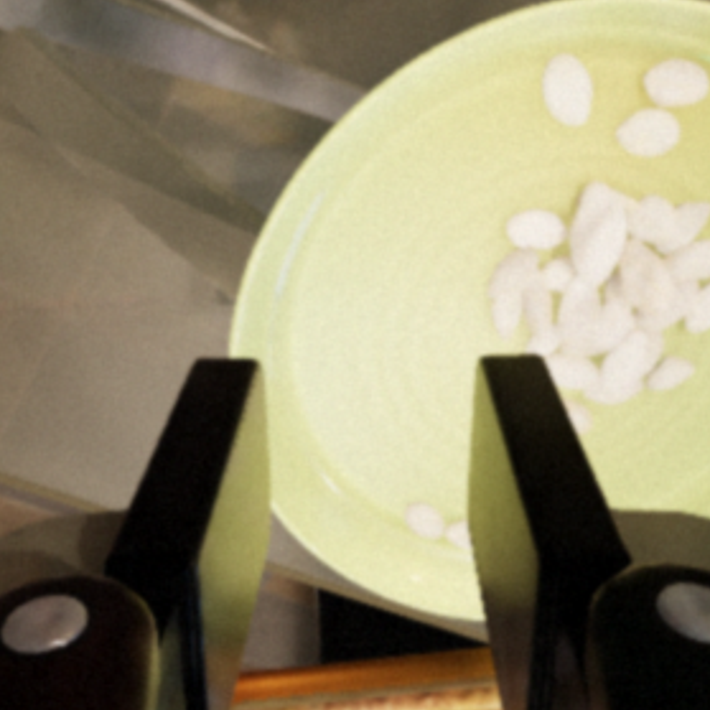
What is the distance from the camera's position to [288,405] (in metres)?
0.23

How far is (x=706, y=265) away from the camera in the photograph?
222mm

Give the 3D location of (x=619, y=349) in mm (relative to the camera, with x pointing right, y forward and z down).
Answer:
(76, 229, -2)

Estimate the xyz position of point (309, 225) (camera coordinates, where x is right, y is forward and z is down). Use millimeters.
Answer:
(-12, 205, -34)

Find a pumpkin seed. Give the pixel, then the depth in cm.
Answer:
(571,332), 22.6 cm

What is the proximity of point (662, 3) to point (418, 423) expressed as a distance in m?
0.13

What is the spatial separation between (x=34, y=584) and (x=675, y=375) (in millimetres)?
221

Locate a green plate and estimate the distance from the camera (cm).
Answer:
[365,237], 21.0 cm

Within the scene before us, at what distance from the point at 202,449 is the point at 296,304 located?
15.0 centimetres

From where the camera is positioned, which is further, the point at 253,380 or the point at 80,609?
the point at 253,380

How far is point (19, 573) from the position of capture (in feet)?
0.19

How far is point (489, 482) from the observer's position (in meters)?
0.08

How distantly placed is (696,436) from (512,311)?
0.08 meters

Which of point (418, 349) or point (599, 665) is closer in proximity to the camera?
point (599, 665)

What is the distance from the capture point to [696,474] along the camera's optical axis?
26.3cm

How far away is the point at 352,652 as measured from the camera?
113.1 centimetres

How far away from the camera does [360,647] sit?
112.8 cm

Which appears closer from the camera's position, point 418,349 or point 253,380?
point 253,380

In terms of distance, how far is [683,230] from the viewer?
0.22m
